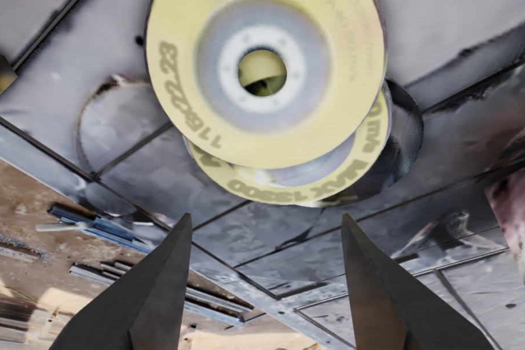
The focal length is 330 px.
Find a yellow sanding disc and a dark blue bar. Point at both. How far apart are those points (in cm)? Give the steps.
Yellow sanding disc: pixel (338, 96), depth ~ 15.0 cm
Dark blue bar: pixel (80, 215), depth ~ 133.6 cm
Difference across the image ~ 81.0 cm
Depth difference = 133.6 - 15.0 = 118.6 cm
Straight-line distance = sqrt(difference across the image**2 + depth difference**2) = sqrt(81.0**2 + 118.6**2) = 143.6 cm
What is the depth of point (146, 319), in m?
0.11
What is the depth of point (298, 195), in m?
0.20
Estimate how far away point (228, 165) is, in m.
0.19
